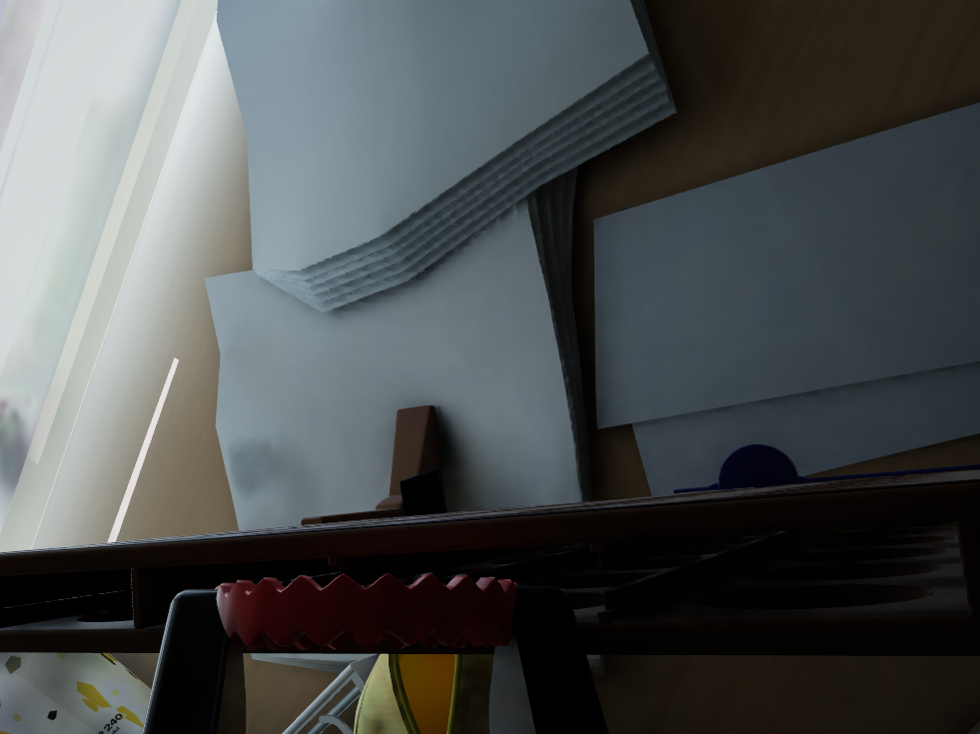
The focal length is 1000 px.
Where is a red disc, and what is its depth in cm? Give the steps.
Location: (273, 619)
Edges: (218, 613), (514, 609)
Size in the image = √((514 − 218)² + (613 − 609)²) = 296 px
Physical size ≈ 2.9 cm
Depth = focal length × physical size ÷ size in the image = 1000 × 2.9 ÷ 296 = 9.8 cm
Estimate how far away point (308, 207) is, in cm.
41.4
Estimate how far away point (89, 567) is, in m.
0.151
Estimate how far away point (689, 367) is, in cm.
34.2
